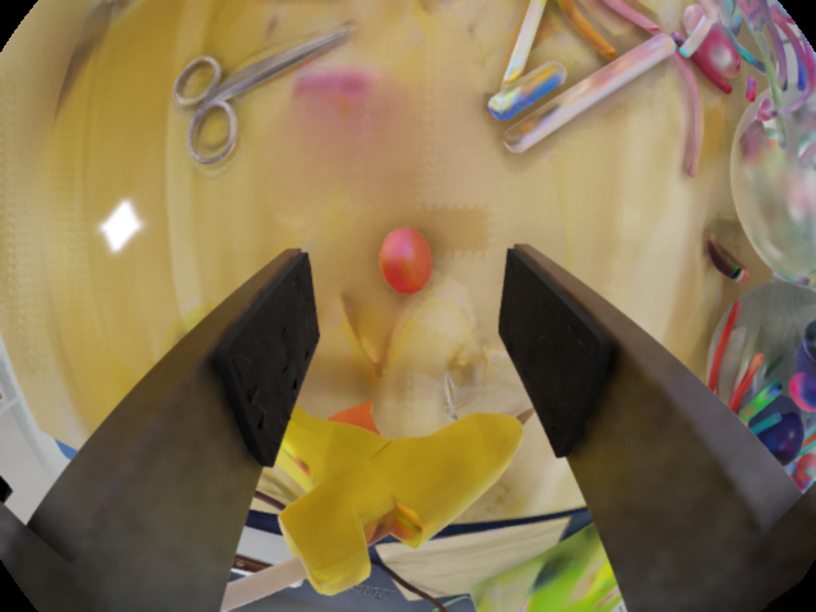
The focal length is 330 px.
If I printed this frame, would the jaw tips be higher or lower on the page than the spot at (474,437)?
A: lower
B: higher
B: higher

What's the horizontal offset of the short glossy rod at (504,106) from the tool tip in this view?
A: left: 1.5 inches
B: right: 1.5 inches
B: right: 1.5 inches

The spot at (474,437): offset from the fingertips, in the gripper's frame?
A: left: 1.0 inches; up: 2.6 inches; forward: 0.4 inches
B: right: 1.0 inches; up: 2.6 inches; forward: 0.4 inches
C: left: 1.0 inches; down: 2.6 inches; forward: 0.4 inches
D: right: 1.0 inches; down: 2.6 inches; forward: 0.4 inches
D: right: 1.0 inches; down: 2.6 inches; forward: 0.4 inches

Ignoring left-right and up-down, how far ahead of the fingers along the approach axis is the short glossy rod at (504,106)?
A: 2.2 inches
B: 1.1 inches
A: 2.2 inches

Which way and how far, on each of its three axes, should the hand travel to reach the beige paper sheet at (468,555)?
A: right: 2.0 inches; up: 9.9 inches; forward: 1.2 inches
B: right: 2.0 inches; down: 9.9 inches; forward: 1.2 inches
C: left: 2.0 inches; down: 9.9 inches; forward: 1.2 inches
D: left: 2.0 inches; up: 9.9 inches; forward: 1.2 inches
B: right: 2.0 inches; down: 9.9 inches; forward: 1.2 inches

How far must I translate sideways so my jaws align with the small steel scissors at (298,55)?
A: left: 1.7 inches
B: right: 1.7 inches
A: left: 1.7 inches

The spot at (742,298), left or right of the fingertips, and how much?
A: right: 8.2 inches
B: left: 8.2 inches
A: right: 8.2 inches

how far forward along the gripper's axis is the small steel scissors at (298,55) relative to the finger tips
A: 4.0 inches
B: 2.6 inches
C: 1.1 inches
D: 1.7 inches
B: 2.6 inches

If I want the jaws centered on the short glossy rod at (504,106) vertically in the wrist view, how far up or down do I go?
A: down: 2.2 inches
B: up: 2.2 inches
B: up: 2.2 inches

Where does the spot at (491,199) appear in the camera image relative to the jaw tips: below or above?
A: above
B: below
A: above

